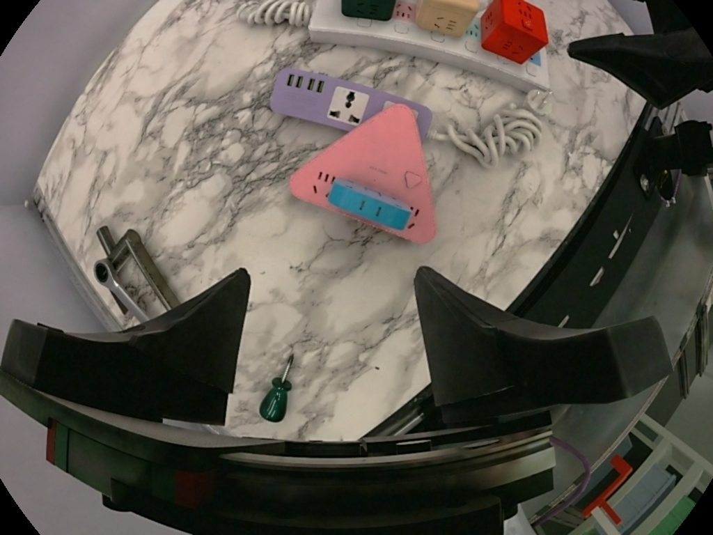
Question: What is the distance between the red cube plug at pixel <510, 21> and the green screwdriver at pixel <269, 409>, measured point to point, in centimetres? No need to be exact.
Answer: 50

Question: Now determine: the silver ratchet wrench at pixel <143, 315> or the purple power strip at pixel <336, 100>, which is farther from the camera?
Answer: silver ratchet wrench

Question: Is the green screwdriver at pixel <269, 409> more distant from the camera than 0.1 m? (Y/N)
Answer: Y

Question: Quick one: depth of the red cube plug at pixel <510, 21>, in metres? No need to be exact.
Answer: 0.18

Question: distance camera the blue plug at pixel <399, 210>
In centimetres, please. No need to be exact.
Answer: 20

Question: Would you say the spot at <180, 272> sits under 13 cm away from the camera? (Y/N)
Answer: N

